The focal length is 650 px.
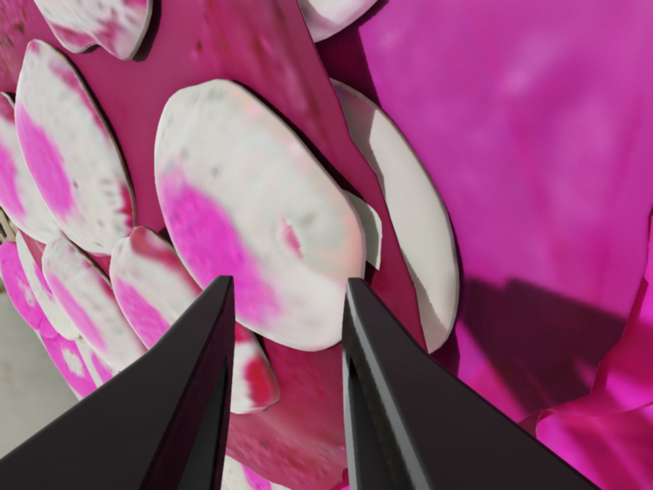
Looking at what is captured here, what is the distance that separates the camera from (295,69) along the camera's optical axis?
136mm

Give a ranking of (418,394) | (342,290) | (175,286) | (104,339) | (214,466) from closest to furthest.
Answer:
(418,394) → (214,466) → (342,290) → (175,286) → (104,339)

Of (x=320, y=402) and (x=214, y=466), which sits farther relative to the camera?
(x=320, y=402)

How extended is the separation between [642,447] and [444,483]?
106mm

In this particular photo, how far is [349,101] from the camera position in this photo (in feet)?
0.465

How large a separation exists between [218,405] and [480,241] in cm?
6.6

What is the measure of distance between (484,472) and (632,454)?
10.5cm

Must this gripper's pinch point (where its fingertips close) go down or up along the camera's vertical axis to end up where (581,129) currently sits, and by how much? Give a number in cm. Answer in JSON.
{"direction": "up", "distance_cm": 3.0}

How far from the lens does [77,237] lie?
25.4 centimetres

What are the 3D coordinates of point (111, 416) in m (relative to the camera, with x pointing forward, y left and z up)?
(0.067, 0.022, -0.018)

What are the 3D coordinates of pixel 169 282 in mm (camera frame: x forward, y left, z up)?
(201, 49, -12)

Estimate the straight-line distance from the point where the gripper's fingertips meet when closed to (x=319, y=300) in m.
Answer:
0.036

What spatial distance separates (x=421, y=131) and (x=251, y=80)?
1.65 inches

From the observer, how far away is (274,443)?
10.62 inches

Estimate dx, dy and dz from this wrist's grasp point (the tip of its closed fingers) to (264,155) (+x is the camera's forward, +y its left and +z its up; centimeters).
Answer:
(2.4, 0.7, 3.1)

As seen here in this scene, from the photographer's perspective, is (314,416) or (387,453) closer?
(387,453)

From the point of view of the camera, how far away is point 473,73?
0.390 feet

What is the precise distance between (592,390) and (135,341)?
0.206 m

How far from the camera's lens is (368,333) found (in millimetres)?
91

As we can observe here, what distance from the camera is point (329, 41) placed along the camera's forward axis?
0.467 feet

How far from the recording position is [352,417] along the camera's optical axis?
10.6cm

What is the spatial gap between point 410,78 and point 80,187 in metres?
0.138

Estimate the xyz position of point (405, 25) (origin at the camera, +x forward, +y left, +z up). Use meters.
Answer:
(0.125, -0.015, 0.043)

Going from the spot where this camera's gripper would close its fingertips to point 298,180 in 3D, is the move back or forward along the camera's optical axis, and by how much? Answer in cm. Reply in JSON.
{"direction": "forward", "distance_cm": 2.3}

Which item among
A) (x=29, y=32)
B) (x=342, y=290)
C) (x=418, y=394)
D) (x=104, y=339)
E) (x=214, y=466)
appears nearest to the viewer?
(x=418, y=394)

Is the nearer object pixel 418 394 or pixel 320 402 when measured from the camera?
pixel 418 394

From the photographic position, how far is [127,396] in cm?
7.2
